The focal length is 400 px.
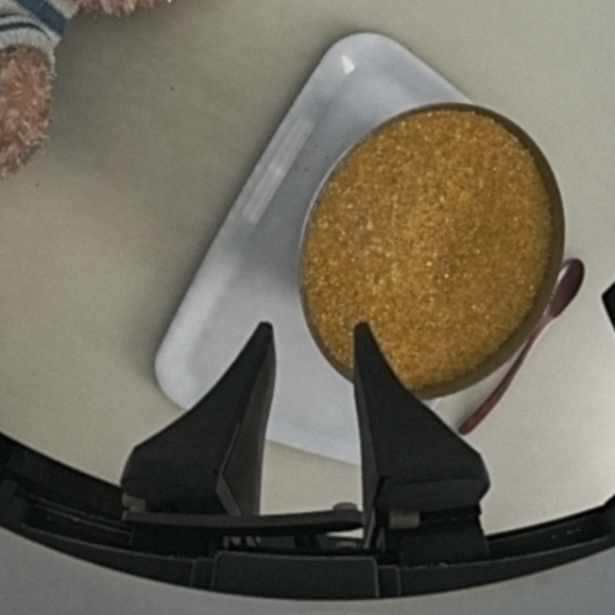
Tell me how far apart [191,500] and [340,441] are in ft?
0.77

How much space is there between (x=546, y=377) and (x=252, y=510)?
33.8 cm

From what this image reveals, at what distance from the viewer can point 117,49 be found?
17.8 cm

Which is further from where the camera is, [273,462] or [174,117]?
[273,462]

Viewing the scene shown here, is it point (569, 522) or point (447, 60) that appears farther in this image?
point (447, 60)

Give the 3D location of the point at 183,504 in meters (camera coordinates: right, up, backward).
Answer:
(-0.027, -0.044, -0.079)

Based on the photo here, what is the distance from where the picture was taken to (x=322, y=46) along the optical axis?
7.88 inches

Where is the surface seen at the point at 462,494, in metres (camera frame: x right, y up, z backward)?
(0.032, -0.041, -0.077)

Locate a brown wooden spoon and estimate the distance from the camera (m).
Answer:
(576, 279), 0.292 m

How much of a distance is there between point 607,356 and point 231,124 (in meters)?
0.43

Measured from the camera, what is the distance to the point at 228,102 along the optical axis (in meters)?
0.20

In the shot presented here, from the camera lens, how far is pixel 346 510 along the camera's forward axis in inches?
2.41

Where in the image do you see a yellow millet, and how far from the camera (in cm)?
[400,236], 17.8 cm

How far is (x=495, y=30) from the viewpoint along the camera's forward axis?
0.21 meters

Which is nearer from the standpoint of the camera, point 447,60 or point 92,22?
point 92,22

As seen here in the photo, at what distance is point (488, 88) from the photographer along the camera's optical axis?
22.7cm

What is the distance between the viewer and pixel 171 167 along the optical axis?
21.1cm

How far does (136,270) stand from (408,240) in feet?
0.52

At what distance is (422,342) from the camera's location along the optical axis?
20.0 cm
